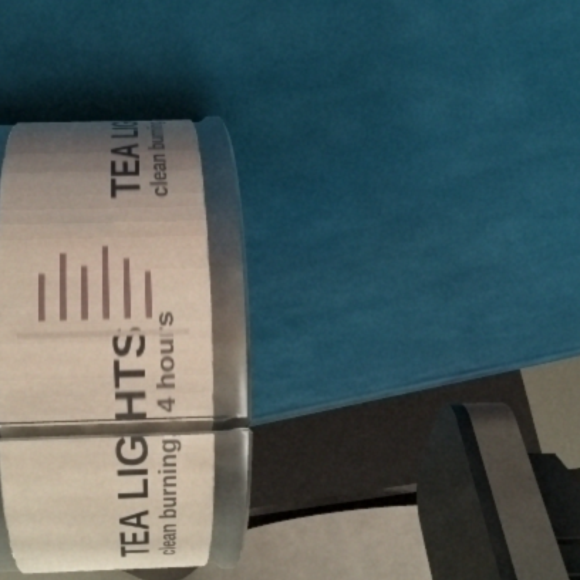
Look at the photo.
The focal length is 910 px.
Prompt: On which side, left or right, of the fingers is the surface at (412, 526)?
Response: right

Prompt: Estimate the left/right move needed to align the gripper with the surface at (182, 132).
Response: right by 6 millimeters

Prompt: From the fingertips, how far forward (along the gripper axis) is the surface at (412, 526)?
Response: 87 millimeters

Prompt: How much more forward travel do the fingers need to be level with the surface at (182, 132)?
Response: 24 millimeters

